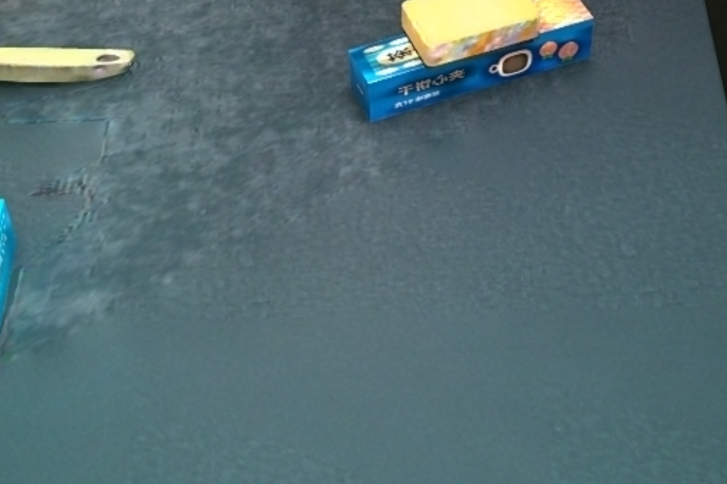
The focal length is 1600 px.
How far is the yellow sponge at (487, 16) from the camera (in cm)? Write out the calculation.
Actual size ≈ 11.9 cm
Endpoints: (407, 38), (535, 4)
Size in the image = √((535 − 407)² + (38 − 4)²) = 132 px
Depth = focal length × actual size ÷ size in the image = 1600 × 11.9 ÷ 132 = 144.2 cm
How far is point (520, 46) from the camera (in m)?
1.466
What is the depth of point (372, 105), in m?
1.453
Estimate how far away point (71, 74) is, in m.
1.519
